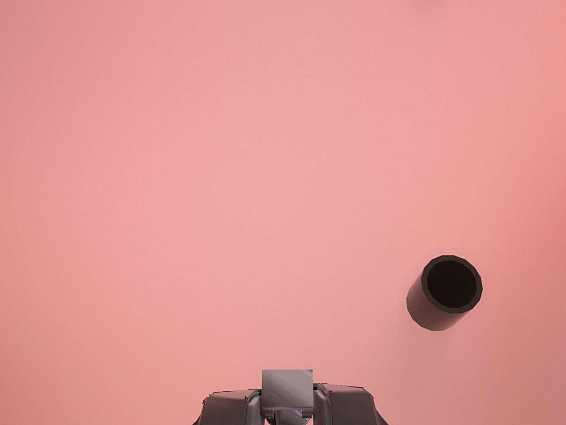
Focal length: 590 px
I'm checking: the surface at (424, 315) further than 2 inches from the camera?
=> yes
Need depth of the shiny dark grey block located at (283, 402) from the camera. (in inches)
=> about 4.5 inches
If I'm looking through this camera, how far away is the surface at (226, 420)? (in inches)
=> about 3.4 inches
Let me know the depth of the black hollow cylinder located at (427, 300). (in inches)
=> about 5.5 inches
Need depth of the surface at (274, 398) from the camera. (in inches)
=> about 4.5 inches
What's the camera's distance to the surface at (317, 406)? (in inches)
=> about 4.2 inches
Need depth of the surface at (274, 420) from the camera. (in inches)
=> about 4.9 inches
